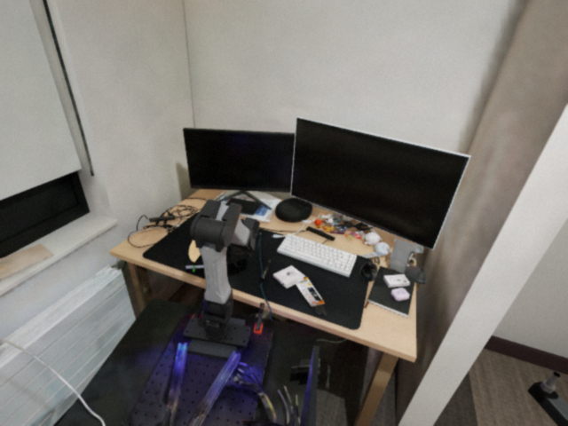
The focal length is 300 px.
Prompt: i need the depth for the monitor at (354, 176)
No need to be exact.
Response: 4 feet

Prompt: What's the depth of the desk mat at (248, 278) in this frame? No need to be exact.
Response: 4 feet

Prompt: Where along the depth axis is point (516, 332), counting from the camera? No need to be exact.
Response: 6 feet

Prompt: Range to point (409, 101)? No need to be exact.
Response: 5 feet

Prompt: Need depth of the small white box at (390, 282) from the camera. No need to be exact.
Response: 4 feet

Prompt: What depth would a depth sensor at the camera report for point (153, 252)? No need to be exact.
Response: 4 feet

